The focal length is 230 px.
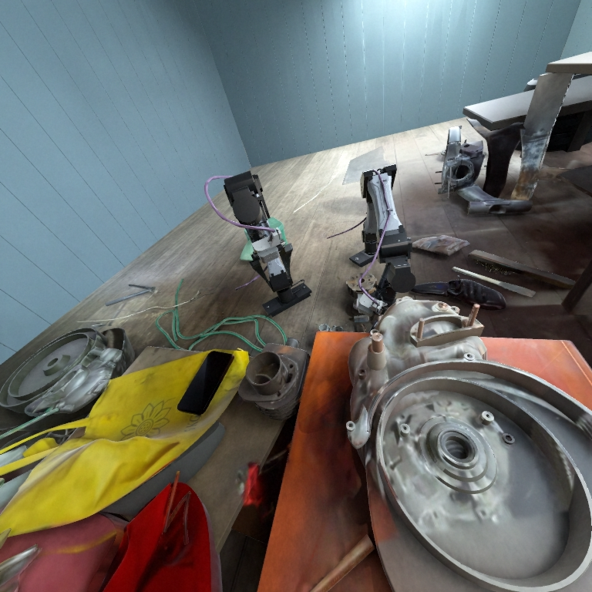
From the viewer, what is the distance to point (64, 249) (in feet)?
4.739

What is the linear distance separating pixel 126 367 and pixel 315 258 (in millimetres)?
928

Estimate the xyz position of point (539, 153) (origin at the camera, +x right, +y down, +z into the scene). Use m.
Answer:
(1.004, -0.587, 0.946)

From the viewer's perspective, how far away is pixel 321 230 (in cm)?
140.0

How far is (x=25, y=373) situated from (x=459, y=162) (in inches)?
75.88

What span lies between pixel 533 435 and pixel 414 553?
186 mm

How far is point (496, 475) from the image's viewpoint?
0.252 m

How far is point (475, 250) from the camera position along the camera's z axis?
872 mm

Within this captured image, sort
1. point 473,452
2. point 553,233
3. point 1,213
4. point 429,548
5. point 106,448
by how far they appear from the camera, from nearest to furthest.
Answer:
point 429,548 → point 473,452 → point 106,448 → point 553,233 → point 1,213

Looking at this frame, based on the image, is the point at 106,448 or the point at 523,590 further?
the point at 106,448

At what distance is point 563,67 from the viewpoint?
79.0cm

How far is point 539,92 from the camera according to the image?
0.882 metres

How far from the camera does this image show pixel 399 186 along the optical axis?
158.9cm

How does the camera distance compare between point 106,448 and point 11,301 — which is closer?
point 106,448

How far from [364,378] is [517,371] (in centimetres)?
19.3

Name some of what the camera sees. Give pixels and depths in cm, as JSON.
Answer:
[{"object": "grey engine cylinder", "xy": [263, 388], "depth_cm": 43.2}, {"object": "black shoe", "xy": [466, 295], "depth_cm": 74.1}, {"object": "black smartphone", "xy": [197, 387], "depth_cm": 59.1}, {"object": "yellow cloth bag", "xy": [116, 435], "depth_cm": 54.9}]

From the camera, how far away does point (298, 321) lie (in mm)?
892

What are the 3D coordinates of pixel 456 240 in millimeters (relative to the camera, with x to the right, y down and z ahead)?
(647, -222, 923)
